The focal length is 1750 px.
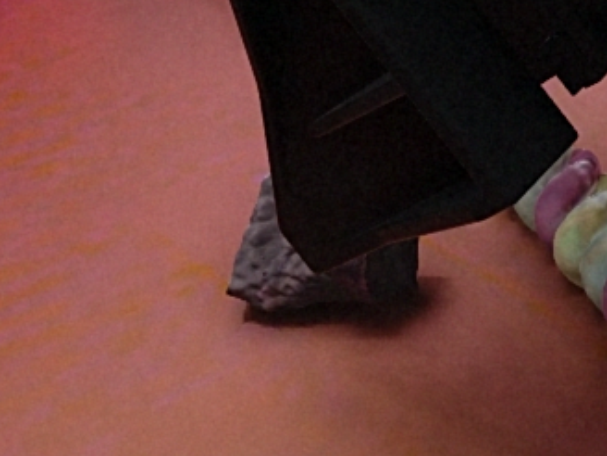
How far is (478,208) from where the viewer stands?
0.266 meters

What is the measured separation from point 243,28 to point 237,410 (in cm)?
8.7

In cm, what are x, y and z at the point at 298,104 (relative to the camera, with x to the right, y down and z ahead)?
(-0.1, -2.2, 30.7)

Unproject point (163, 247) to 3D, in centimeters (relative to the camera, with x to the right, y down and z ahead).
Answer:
(-3.1, 0.4, 38.7)

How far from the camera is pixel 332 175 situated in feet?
1.025

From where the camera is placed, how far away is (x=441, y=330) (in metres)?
0.361

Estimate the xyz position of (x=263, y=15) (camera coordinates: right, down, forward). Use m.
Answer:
(-0.007, -0.036, 0.294)

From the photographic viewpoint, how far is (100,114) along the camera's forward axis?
1.409 ft

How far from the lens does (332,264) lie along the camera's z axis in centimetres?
32.8

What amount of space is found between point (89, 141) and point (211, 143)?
0.098 feet

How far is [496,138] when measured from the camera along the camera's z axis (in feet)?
0.866

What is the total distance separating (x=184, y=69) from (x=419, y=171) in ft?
0.517

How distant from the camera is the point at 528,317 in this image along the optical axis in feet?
1.191

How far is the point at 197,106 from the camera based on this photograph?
0.430 metres

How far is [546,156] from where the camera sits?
0.881 ft
